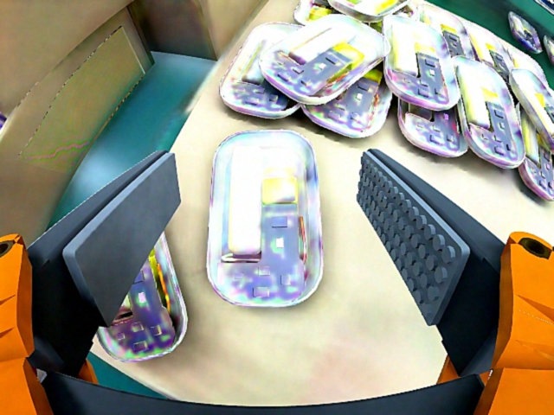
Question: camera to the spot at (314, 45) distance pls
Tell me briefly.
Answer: Somewhere near 150 millimetres.

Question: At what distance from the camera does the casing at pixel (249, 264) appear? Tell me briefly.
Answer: 122 millimetres or so.

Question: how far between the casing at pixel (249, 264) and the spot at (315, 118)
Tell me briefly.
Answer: About 84 millimetres.

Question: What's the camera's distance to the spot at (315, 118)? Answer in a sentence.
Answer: That's 148 millimetres.

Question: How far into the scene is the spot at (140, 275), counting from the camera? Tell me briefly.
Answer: Around 118 millimetres.

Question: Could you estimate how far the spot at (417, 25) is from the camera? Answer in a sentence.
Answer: The depth is 167 millimetres.

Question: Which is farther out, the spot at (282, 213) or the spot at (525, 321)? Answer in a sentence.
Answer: The spot at (282, 213), it's more distant.

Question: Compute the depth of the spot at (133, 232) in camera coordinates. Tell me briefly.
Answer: Approximately 65 millimetres.

